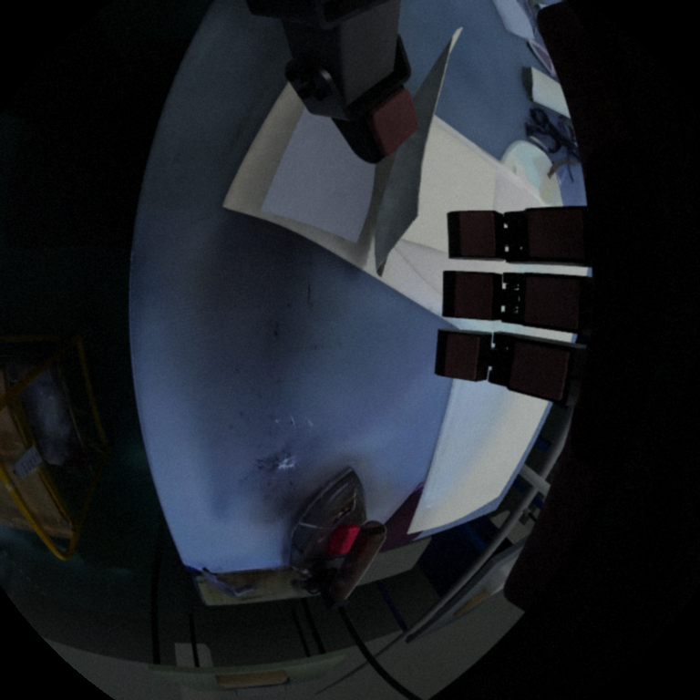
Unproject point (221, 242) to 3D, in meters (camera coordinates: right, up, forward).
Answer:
(-0.107, 0.089, 0.213)

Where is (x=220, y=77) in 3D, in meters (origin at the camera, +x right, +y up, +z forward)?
(-0.112, 0.235, 0.153)

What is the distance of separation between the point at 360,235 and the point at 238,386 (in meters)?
0.182

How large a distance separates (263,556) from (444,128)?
626 millimetres

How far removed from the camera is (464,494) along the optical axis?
49.2 cm

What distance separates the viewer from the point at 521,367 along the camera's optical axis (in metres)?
0.127

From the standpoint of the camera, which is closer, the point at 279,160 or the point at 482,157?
the point at 279,160

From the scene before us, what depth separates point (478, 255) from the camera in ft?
0.449

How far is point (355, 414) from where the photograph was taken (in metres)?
0.324

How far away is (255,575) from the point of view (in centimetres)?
37.7

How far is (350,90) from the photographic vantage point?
0.208ft

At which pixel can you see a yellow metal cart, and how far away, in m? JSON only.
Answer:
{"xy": [111, 433], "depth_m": 0.872}

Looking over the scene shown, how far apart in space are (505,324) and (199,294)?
1.214ft

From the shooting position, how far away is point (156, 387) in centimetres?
23.1

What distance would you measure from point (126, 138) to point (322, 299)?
51.4cm

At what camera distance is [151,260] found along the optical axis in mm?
195

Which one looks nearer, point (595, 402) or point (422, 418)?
point (595, 402)

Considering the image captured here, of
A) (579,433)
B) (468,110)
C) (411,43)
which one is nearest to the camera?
(579,433)
